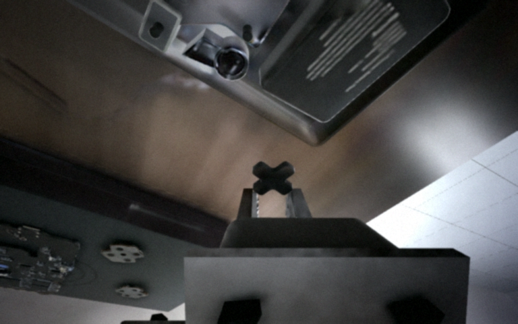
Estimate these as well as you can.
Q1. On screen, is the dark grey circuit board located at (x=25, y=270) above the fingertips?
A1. no

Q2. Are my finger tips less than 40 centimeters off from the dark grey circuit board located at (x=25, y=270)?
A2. yes

